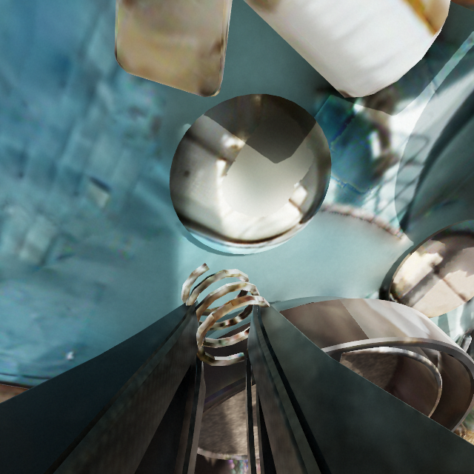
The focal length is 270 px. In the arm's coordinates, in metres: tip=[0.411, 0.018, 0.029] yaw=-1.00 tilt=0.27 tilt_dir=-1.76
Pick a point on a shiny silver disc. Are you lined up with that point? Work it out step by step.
Shiny silver disc: pixel (253, 204)
Where the gripper would land: (204, 227)
Error right in the picture ~ 0.022 m
Error up in the picture ~ 0.008 m
Picture right, in the arm's axes = (cos(yaw), sin(yaw)) = (cos(-1.00), sin(-1.00)) = (0.540, -0.841)
Picture up, in the arm's axes = (-sin(yaw), cos(yaw)) = (0.841, 0.540)
Move = error right * picture right + error up * picture up = 0.022 * (0.540, -0.841) + 0.008 * (0.841, 0.540) = (0.019, -0.014) m
Goal = tip + move = (0.411, 0.018) + (0.019, -0.014) = (0.430, 0.004) m
Distance to move = sqrt(0.019**2 + (-0.014)**2) = 0.024 m
Lined up (within 0.02 m)? 0.024 >= 0.02, so no
